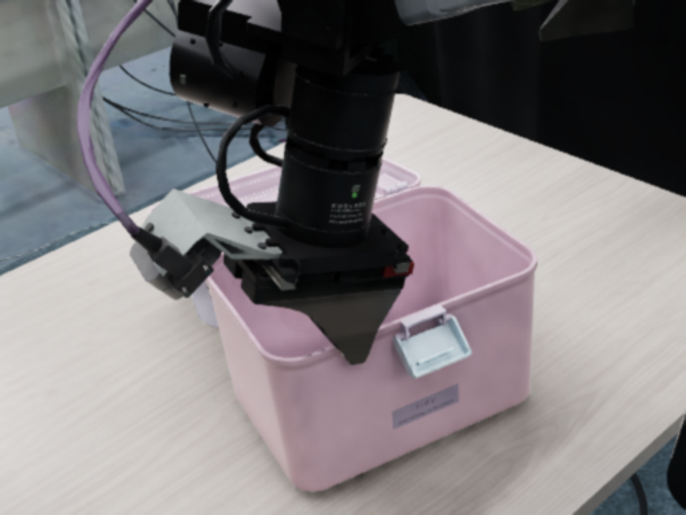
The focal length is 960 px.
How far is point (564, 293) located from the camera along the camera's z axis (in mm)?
872

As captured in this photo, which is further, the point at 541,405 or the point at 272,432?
the point at 541,405

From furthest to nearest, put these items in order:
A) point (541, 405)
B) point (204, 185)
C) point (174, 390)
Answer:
point (204, 185) → point (174, 390) → point (541, 405)

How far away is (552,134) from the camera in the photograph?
1.822 meters

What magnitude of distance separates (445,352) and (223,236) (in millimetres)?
200

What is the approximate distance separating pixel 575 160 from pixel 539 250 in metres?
0.186

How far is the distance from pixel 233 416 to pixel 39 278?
311 mm

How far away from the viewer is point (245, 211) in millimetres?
529

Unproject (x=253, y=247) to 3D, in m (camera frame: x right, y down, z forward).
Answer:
(-0.050, -0.006, 0.533)

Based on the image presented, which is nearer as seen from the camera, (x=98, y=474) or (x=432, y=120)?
(x=98, y=474)

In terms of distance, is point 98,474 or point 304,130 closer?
point 304,130

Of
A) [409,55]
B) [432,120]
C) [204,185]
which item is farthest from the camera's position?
[409,55]

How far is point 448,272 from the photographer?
832mm

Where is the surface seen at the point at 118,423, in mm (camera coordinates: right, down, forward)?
(-183, 135, 780)

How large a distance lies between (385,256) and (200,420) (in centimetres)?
28.6

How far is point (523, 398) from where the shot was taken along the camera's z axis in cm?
74.7

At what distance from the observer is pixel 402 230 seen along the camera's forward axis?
2.659 feet

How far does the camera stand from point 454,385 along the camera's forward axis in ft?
2.303

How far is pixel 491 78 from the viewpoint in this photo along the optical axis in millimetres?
1991

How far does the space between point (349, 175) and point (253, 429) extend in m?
0.300

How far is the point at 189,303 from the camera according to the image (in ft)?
2.983

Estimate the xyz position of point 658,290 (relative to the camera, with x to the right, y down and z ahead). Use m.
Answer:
(0.284, 0.030, 0.863)

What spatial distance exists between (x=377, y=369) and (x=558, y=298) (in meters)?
0.273
